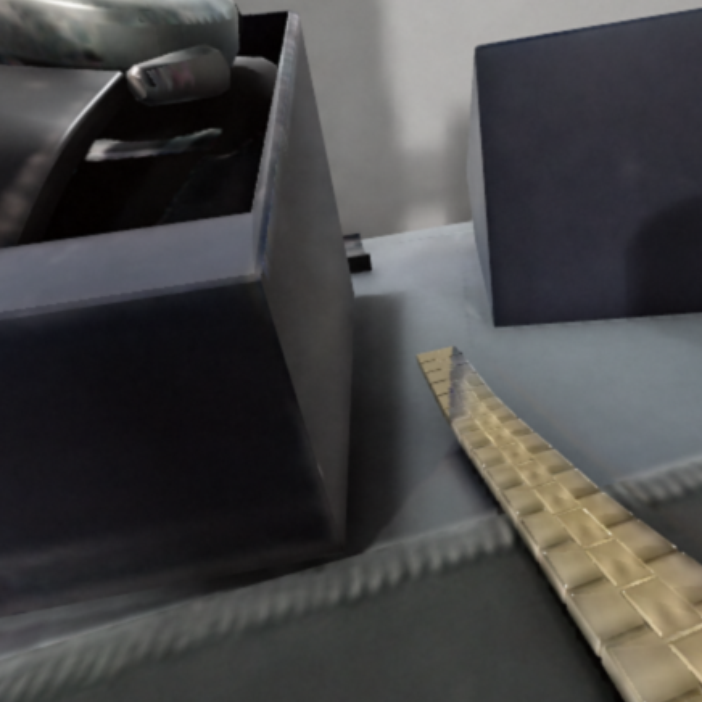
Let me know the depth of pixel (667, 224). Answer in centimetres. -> 7.7
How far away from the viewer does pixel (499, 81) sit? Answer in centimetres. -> 8.0
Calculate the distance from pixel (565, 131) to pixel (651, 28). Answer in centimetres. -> 2.3
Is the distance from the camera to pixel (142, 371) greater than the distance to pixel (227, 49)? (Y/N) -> N
